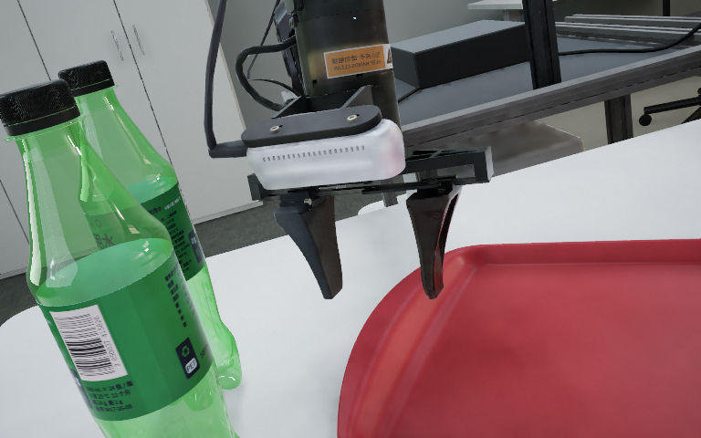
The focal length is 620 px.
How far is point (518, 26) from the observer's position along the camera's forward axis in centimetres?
113.8

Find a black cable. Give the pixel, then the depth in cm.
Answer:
[600,50], 107.3 cm

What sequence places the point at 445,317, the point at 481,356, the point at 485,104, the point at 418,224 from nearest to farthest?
the point at 418,224
the point at 481,356
the point at 445,317
the point at 485,104

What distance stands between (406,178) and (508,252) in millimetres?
847

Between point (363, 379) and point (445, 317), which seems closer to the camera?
point (363, 379)

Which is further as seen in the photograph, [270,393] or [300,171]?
[270,393]

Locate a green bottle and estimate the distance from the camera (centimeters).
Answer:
[124,350], 26.3 centimeters

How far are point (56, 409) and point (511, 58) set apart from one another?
3.177ft

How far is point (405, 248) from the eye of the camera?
1.986 feet

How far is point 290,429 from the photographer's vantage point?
1.293 ft

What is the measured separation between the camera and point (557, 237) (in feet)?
1.811

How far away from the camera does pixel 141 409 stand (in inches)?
10.73

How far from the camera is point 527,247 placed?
1.687 ft

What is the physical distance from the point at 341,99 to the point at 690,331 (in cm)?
26.1

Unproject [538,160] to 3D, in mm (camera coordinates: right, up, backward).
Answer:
(336, 105, -1099)

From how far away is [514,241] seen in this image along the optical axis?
0.565 metres

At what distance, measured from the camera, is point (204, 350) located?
0.295 m

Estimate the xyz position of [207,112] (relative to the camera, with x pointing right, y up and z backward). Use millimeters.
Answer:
(-77, 58, -333)

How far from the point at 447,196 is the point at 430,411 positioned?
13.0 cm
